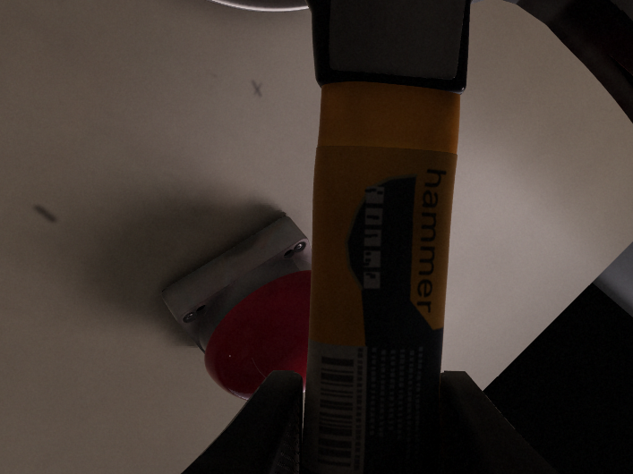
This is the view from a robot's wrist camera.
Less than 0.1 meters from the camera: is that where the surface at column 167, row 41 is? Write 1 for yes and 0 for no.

0

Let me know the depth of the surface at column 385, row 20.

0.099 meters

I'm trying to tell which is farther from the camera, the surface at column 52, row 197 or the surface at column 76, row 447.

the surface at column 76, row 447

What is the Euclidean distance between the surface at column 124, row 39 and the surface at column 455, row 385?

0.193 meters

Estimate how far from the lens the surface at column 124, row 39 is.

0.240 meters

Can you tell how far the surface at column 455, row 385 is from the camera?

0.109 meters

